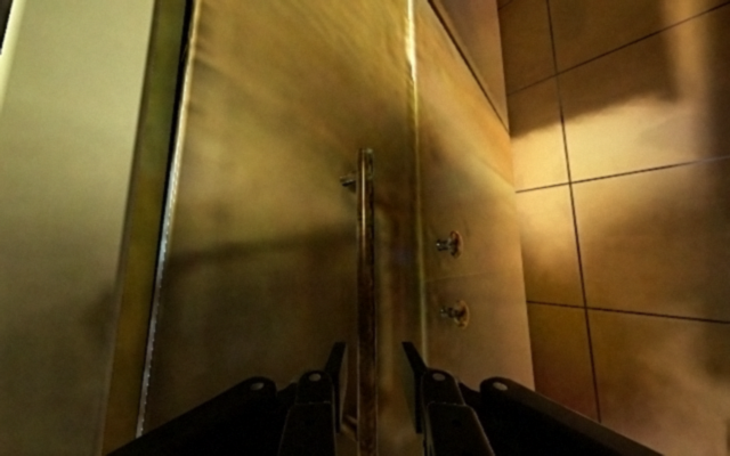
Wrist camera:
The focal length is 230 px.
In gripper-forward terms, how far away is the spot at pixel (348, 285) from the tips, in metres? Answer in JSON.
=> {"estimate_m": 0.035}
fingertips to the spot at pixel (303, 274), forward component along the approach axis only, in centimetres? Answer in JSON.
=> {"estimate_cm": 0.8}
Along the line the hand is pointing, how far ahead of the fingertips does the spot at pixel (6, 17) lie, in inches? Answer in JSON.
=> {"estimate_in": 1.3}
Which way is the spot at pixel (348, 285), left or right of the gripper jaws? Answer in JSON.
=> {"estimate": "left"}
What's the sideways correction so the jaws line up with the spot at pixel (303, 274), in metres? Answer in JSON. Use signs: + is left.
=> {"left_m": 0.041}
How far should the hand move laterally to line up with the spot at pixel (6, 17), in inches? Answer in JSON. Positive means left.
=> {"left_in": 11.9}
